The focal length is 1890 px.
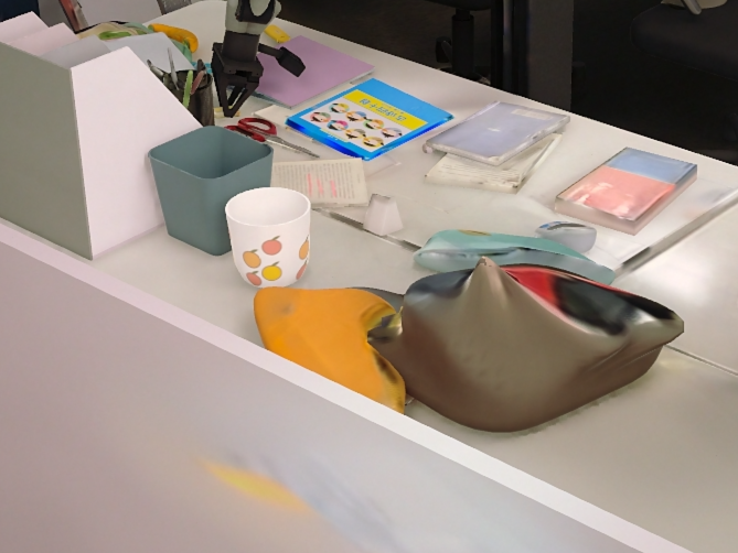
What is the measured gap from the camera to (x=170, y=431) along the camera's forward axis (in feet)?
7.310

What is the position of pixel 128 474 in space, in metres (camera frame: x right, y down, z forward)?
(-0.297, 0.245, 2.331)

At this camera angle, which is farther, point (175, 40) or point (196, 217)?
point (175, 40)

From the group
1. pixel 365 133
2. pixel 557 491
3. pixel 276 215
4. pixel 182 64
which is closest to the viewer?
pixel 557 491

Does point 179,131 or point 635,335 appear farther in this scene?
point 179,131

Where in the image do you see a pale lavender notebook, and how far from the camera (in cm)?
(514, 133), 293.0 cm

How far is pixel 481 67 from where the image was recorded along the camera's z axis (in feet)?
15.475

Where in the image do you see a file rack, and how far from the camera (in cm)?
[78,149], 257.0 cm

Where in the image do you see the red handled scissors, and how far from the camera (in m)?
(253, 133), 2.990 m

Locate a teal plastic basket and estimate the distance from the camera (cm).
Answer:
(207,160), 274.2 cm

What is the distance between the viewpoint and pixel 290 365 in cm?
205.6

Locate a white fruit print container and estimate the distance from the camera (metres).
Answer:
[257,232], 2.509 metres

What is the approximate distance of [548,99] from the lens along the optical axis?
3.335 m

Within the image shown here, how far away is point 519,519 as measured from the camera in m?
1.854

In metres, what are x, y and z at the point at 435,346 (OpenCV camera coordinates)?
(0.078, 0.082, 2.215)

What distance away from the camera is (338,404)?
1.984 m

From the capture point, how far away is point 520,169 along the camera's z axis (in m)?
2.843

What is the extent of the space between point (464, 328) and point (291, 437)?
0.268 metres

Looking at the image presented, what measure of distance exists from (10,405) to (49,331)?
0.188 metres

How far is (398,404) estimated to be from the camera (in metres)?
2.240

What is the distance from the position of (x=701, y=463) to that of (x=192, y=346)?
602 mm

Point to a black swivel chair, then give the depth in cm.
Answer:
[736, 34], 399.3 cm

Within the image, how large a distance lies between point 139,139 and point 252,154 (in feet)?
0.531
